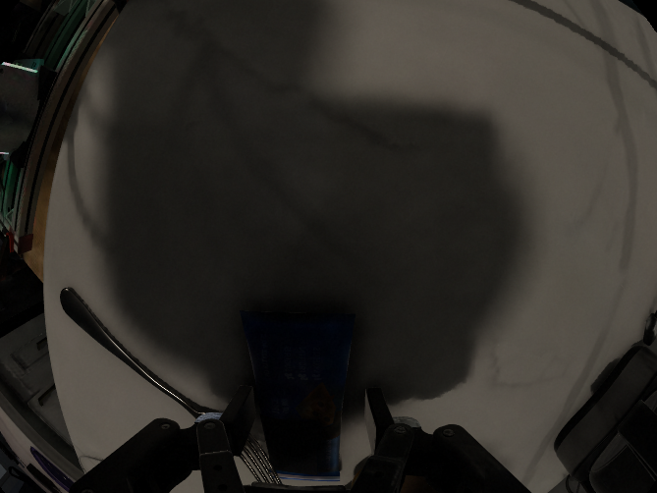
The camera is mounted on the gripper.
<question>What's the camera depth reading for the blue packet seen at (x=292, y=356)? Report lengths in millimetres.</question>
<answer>about 112 millimetres</answer>
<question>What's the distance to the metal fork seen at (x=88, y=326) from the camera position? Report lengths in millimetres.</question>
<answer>about 124 millimetres</answer>
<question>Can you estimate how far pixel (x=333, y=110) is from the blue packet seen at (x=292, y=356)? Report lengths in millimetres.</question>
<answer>about 105 millimetres</answer>
